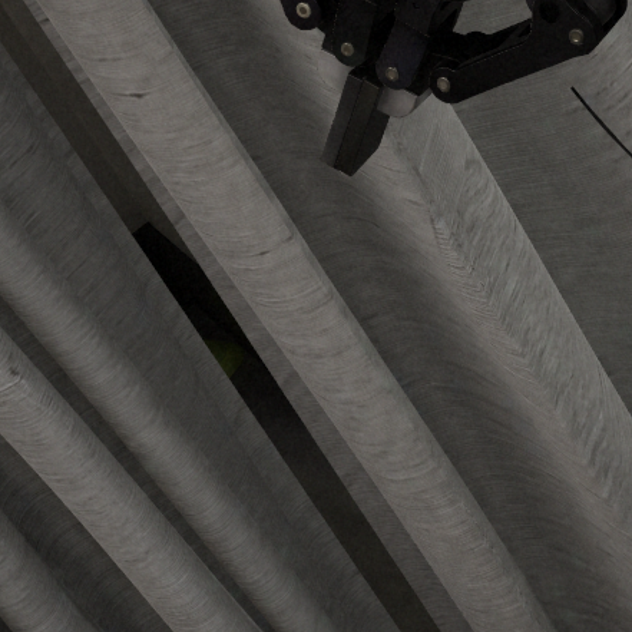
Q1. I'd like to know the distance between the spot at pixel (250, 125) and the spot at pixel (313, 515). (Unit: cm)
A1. 42.4 centimeters

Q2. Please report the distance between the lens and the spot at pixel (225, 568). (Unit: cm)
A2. 115.4 centimeters

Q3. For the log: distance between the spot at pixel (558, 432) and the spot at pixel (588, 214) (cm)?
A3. 17.7 centimeters

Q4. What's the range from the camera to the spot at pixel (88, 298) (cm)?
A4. 112.9 centimeters

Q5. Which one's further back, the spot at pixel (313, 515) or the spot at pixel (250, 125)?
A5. the spot at pixel (313, 515)

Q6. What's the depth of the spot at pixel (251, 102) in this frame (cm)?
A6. 101.4 centimeters

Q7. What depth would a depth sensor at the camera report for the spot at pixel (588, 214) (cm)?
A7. 119.7 centimeters

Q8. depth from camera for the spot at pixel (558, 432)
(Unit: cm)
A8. 106.1 centimeters

